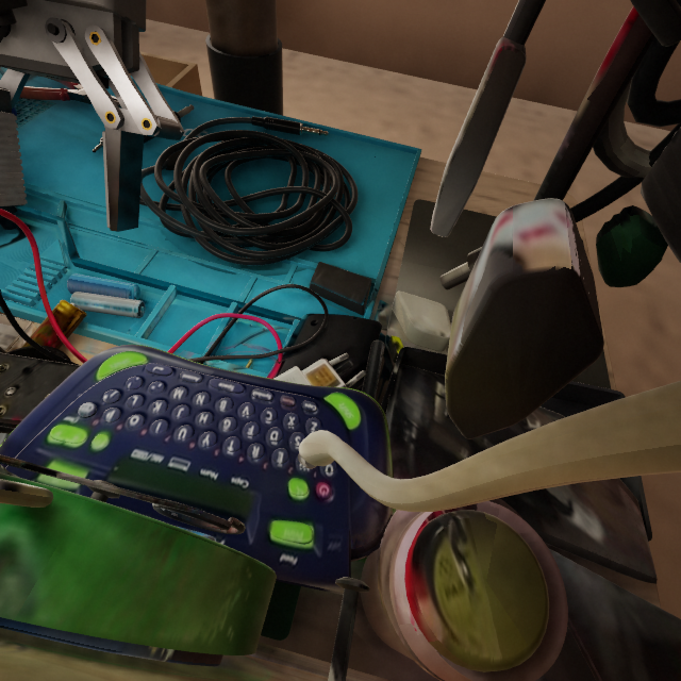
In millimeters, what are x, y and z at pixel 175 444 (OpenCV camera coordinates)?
(-69, 43, 167)

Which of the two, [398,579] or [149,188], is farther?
[149,188]

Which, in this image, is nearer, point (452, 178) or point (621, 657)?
point (452, 178)

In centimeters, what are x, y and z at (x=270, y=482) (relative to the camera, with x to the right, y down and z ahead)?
(-2.8, 5.7, 16.3)

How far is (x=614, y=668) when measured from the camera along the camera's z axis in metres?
0.159

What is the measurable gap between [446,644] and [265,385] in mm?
125

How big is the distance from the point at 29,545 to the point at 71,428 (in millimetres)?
117

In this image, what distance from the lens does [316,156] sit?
15.97 inches

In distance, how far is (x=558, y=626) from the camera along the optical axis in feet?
0.420

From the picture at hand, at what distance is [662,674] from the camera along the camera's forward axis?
0.160 meters

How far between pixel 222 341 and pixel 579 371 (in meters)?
0.248

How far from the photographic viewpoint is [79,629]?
6.3cm

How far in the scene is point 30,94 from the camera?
0.441 metres

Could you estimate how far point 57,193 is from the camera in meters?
0.368

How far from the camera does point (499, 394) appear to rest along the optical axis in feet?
0.394

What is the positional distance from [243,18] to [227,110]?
1.328 ft

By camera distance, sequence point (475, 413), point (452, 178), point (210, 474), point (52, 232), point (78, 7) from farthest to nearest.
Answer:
1. point (52, 232)
2. point (78, 7)
3. point (210, 474)
4. point (475, 413)
5. point (452, 178)

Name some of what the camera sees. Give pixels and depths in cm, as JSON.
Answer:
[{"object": "black audio cable", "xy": [231, 150], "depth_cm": 43.1}]
